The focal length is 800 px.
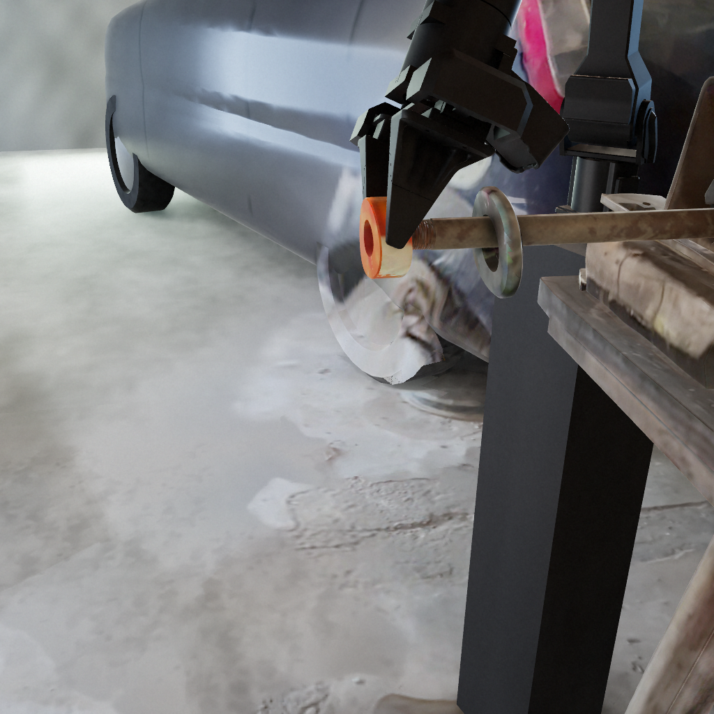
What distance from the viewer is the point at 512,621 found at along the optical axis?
3.299ft

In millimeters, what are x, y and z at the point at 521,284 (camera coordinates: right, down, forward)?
(178, -78, 870)

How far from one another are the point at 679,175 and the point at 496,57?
18.5 centimetres

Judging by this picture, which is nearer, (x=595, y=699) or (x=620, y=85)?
(x=620, y=85)

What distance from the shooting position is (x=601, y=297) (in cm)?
64.2

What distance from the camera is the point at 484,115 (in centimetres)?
42.2

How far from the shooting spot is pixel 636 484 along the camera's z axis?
945 mm

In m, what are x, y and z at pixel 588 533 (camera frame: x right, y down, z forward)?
(0.269, 0.206, 0.933)

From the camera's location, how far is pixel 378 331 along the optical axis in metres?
2.098

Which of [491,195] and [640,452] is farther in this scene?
[640,452]

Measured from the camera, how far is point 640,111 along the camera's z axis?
29.86 inches

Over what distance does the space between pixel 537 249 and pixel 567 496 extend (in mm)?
275

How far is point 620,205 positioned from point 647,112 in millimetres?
154

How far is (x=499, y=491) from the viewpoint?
97.8cm

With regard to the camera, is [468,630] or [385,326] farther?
[385,326]

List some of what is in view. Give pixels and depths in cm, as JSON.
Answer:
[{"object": "thick orange ring", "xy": [388, 263], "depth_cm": 49.2}, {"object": "long metal pipe", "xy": [613, 231], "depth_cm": 53.2}]

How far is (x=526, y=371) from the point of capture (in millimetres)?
890

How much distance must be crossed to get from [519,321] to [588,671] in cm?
49.5
